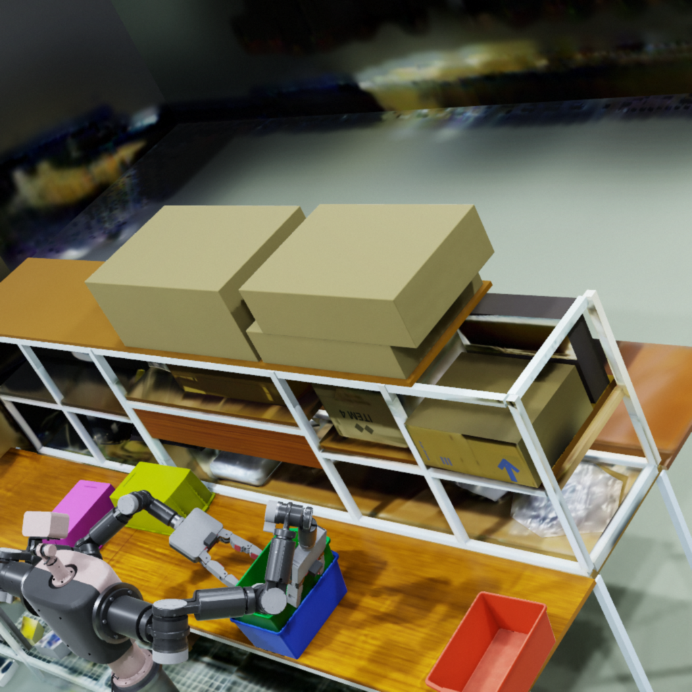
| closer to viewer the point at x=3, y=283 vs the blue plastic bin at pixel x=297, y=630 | blue plastic bin at pixel x=297, y=630 |
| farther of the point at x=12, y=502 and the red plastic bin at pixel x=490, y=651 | point at x=12, y=502 |
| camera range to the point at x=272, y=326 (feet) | 12.7 |
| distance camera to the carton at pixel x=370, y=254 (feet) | 12.1 |
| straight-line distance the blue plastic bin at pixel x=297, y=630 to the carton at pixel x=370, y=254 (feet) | 3.8 |
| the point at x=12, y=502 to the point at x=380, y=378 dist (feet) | 7.4 |
